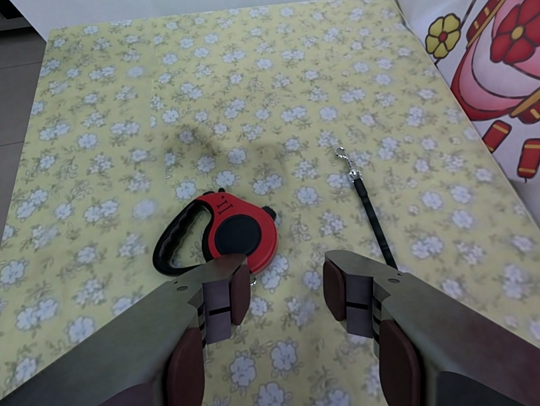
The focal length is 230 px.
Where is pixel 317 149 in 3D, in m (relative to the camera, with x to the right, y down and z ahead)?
(0.064, -0.069, 0.296)

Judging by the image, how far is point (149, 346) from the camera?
0.214 feet

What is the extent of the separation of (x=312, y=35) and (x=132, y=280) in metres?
0.442

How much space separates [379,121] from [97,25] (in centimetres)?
48.7

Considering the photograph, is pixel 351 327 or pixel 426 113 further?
pixel 426 113

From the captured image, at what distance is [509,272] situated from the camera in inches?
8.97

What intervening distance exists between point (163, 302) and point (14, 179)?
162.3 centimetres

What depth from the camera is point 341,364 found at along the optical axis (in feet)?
0.667

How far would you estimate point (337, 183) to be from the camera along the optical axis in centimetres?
27.6

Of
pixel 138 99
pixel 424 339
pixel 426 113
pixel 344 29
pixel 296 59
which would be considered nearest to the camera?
pixel 424 339

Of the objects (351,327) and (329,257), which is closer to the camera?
(351,327)

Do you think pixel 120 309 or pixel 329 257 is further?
pixel 120 309

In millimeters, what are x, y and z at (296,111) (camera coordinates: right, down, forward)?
(39, -128, 321)

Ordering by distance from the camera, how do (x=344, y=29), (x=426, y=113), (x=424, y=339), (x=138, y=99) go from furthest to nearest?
(x=344, y=29) > (x=138, y=99) > (x=426, y=113) > (x=424, y=339)

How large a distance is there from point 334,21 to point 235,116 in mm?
259

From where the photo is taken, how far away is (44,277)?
0.806 ft

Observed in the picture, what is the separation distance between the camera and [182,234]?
24.5 cm

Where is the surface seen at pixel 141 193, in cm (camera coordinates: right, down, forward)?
(-15.3, -1.0, 28.0)

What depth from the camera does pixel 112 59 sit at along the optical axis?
372 mm

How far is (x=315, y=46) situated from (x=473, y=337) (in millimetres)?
426

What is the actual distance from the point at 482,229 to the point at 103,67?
0.564 m

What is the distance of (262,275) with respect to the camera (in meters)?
0.237

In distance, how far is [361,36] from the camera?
378 mm
